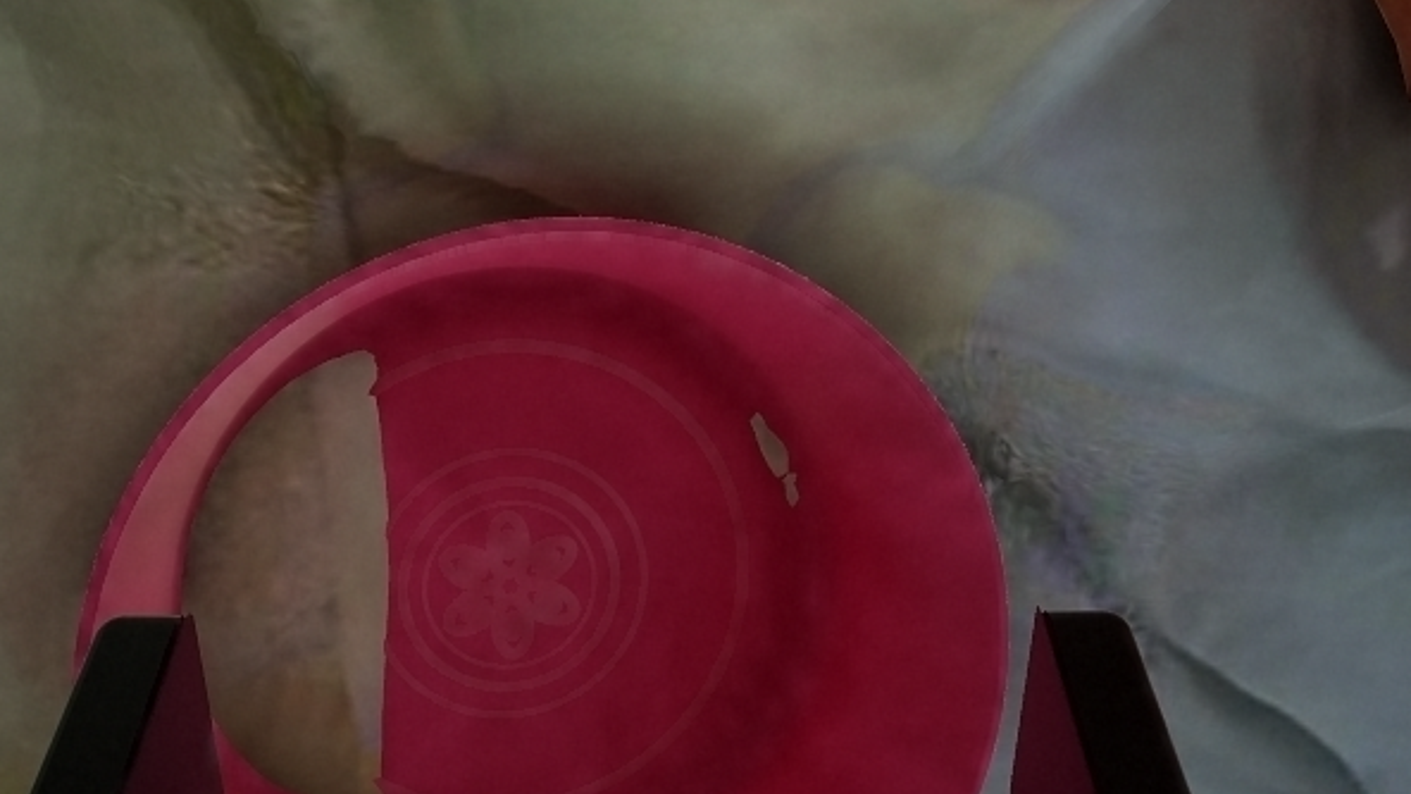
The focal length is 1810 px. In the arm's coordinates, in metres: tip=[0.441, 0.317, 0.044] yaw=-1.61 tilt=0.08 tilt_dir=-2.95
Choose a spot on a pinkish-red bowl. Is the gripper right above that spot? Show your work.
Pinkish-red bowl: at (766, 759)
Spot straight below the gripper: (612, 137)
Offset right in the picture ≈ 0.022 m
Offset up in the picture ≈ -0.103 m
Picture right, in the arm's axes = (cos(yaw), sin(yaw)) = (cos(-1.61), sin(-1.61)) = (-0.039, -0.999)
Picture up, in the arm's axes = (-sin(yaw), cos(yaw)) = (0.999, -0.039)
Move = offset right · picture right + offset up · picture up = 0.022 · (-0.039, -0.999) + (-0.103) · (0.999, -0.039) = (-0.104, -0.018) m
Goal = tip + move = (0.441, 0.317) + (-0.104, -0.018) = (0.337, 0.299) m
Distance to move = √((-0.104)² + (-0.018)²) = 0.106 m
Lined up (within 0.02 m)? 0.106 ≥ 0.02, so no
